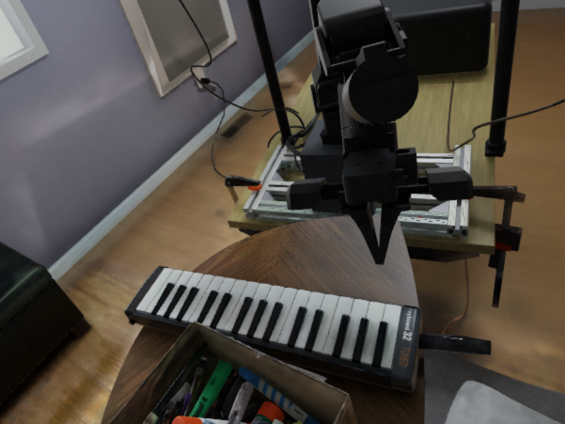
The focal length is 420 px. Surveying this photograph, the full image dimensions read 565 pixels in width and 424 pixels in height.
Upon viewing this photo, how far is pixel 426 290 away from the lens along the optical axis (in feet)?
5.68

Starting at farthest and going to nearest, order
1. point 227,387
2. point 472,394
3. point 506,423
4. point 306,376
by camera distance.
point 472,394 > point 506,423 > point 227,387 > point 306,376

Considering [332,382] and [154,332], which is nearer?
[332,382]

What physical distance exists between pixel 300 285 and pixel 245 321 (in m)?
0.12

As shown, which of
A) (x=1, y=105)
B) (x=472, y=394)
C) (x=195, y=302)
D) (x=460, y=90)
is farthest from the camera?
(x=1, y=105)

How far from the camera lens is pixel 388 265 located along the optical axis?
0.63m

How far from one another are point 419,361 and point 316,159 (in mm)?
479

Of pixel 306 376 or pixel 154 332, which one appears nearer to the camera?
pixel 306 376

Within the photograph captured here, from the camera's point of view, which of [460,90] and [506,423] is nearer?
[506,423]

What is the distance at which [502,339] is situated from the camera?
1536 millimetres

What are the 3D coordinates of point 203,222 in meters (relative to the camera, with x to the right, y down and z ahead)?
(-0.444, 0.055, 2.294)

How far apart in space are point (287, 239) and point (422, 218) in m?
0.35

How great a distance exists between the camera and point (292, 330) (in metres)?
0.53

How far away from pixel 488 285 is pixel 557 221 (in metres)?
0.45

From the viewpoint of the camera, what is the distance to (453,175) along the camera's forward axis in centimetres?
43.5

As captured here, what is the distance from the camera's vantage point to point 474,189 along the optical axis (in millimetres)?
910

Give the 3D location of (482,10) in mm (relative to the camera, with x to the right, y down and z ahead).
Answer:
(549, -561, 1215)

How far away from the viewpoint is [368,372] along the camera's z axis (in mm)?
479

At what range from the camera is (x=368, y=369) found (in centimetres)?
47.9

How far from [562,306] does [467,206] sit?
94.5 cm

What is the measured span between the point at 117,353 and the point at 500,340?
1468 millimetres

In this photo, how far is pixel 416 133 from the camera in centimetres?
120.3

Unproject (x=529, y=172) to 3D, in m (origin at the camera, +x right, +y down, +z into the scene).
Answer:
(1.135, -0.189, 2.094)
